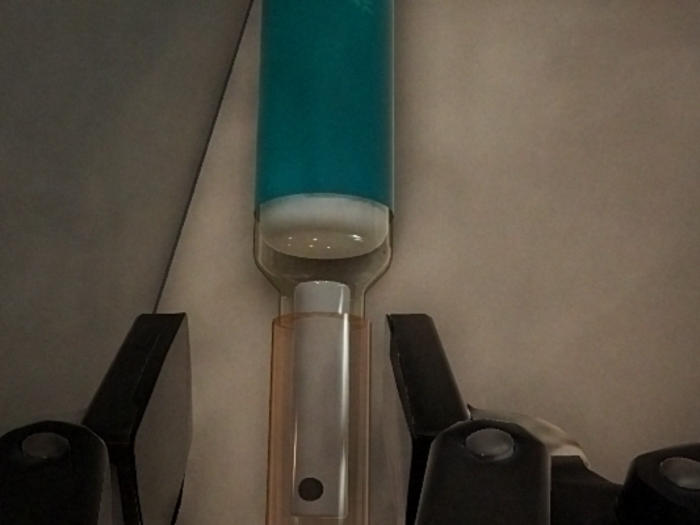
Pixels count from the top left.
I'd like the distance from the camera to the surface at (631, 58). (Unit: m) around 0.163 m
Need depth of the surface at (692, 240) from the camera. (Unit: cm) around 15.3 cm
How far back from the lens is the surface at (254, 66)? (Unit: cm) around 18.3 cm
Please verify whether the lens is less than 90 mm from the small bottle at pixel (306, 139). no
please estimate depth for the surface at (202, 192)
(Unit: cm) around 17.8 cm
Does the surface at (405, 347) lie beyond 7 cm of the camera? yes
